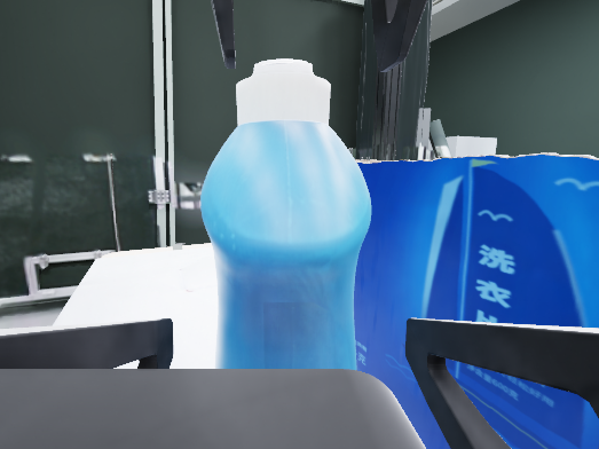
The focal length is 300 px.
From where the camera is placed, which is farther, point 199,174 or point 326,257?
point 199,174

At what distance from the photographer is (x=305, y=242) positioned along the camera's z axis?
64 mm

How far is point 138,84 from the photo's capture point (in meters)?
1.632

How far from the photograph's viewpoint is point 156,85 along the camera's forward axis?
1.646 metres

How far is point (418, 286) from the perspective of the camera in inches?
6.50

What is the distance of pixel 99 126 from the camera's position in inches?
62.38

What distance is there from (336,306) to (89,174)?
6.479 ft

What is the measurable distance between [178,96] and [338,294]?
1.981 metres

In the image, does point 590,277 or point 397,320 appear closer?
point 590,277

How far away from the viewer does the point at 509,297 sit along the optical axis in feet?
0.412

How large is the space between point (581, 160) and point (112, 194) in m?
1.889

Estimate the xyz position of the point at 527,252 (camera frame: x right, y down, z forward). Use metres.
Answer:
(0.084, 0.010, 0.119)

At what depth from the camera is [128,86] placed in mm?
1615

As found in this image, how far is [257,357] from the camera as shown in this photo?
7.6cm

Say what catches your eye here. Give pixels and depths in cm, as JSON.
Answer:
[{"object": "blue plastic bottle", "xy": [274, 242], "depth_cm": 6.3}]

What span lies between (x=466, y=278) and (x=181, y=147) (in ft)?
6.242

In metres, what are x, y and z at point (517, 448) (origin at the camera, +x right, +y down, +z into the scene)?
(0.088, 0.091, 0.130)

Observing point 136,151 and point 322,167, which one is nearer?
point 322,167
